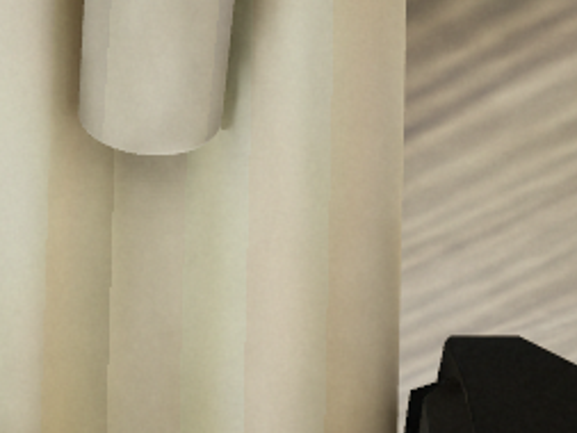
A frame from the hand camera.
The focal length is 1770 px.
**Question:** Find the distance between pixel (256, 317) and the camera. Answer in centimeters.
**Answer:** 10.6 centimeters

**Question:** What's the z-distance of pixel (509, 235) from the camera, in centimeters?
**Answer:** 17.9 centimeters

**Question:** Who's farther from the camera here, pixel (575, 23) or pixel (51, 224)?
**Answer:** pixel (575, 23)

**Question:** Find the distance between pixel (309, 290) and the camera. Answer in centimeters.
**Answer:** 10.6 centimeters

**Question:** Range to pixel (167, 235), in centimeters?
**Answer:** 11.4 centimeters

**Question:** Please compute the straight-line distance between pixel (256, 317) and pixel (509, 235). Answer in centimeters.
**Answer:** 7.7 centimeters

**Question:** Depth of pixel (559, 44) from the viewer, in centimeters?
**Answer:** 15.1 centimeters

